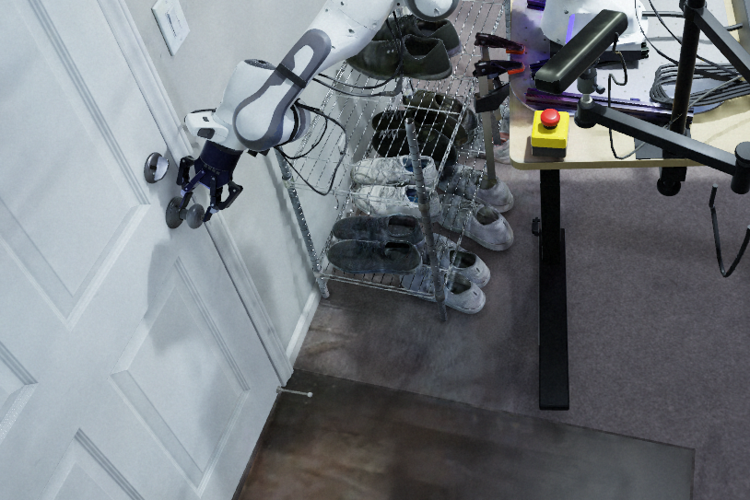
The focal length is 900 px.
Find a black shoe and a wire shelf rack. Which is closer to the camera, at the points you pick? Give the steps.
Black shoe: pixel (431, 57), depth ≈ 255.1 cm
Wire shelf rack: pixel (413, 137), depth ≈ 211.7 cm
Comparison: 211.7 < 255.1
Closer: wire shelf rack
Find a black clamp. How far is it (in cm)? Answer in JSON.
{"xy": [484, 100], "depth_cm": 192.5}
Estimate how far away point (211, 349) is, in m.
2.152
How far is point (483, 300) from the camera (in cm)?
276.3
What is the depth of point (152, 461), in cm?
196.2
